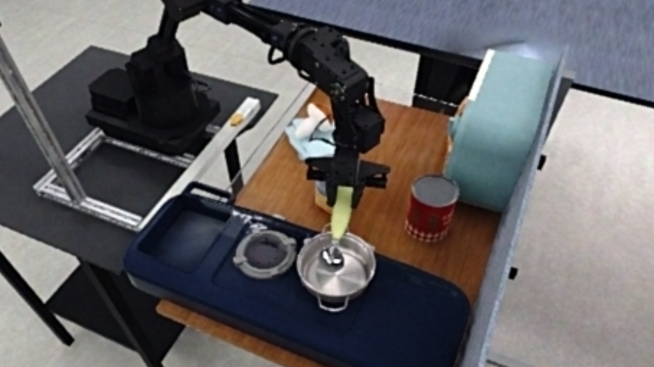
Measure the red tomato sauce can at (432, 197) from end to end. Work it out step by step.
True size ≈ 10.3 cm
Edge pixels: (419, 240), (440, 174)
Size in the image = sqrt((440 - 419)^2 + (240 - 174)^2) = 69 px
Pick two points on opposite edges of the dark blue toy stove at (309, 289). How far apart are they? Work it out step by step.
True size ≈ 47.5 cm
Edge pixels: (147, 223), (459, 351)
Size in the image = sqrt((459 - 147)^2 + (351 - 223)^2) = 337 px
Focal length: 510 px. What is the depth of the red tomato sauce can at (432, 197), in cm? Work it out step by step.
Distance from the camera = focal length * true size / size in the image = 510 * 10.3 / 69 = 76.1 cm
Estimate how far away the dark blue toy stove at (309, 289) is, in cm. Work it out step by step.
Distance from the camera = focal length * true size / size in the image = 510 * 47.5 / 337 = 71.9 cm
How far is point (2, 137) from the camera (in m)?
1.023
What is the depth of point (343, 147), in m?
0.564
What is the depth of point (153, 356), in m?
1.197
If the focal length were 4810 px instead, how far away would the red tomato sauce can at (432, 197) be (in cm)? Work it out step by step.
Distance from the camera = focal length * true size / size in the image = 4810 * 10.3 / 69 = 718.0 cm
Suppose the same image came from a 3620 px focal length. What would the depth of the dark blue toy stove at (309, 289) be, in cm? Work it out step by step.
Distance from the camera = focal length * true size / size in the image = 3620 * 47.5 / 337 = 510.2 cm
